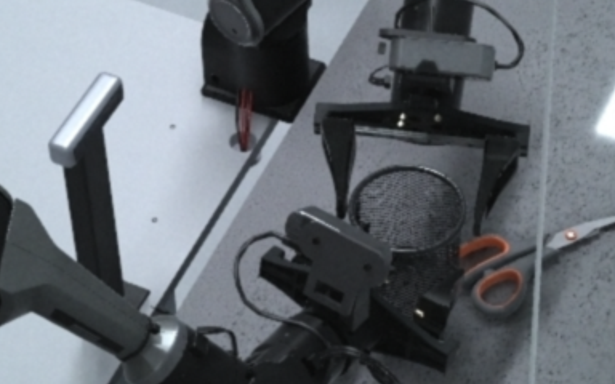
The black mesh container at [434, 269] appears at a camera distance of 6.8 feet.
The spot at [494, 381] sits 6.8 feet from the camera.
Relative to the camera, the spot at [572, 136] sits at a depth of 7.4 feet.
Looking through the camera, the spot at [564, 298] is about 7.0 feet away.
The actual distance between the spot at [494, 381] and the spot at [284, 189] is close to 0.9 feet.
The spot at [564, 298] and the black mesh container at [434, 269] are 0.4 feet apart.
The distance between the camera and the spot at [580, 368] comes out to 6.8 feet.
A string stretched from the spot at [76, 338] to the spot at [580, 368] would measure 1.5 feet.
